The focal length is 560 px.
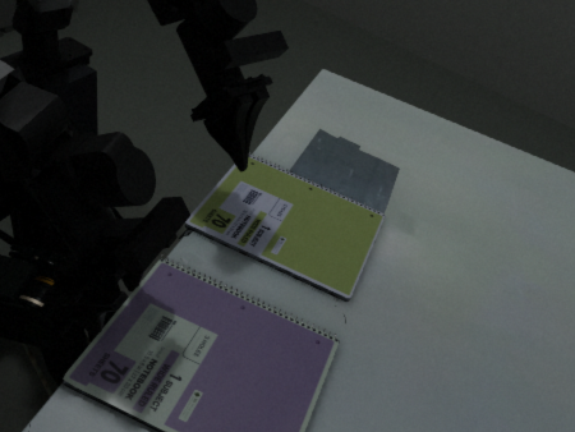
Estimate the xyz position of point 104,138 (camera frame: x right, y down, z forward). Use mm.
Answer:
(-173, -73, 532)

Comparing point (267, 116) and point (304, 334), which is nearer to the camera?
point (304, 334)

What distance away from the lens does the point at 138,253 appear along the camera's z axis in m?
0.533

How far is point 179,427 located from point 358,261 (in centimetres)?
35.4

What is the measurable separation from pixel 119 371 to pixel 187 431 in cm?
10.2

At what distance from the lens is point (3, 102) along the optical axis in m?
0.511

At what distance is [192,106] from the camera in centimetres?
230.7

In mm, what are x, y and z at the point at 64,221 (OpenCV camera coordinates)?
(-224, 6, 570)

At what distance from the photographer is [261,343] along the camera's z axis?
2.266ft

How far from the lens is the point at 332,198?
3.004 feet

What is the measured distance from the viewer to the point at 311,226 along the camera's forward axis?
0.857 m

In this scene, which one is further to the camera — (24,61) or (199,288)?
(24,61)

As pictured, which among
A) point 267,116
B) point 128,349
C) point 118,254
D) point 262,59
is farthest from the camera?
point 267,116

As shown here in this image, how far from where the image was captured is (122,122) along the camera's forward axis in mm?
2136

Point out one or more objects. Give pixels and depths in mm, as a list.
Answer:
- green notebook [295,231]: 842 mm
- purple notebook [217,357]: 664 mm

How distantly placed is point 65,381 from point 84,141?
26.0 centimetres

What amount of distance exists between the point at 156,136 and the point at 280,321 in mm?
1546

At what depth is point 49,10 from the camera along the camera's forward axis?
97.4 centimetres
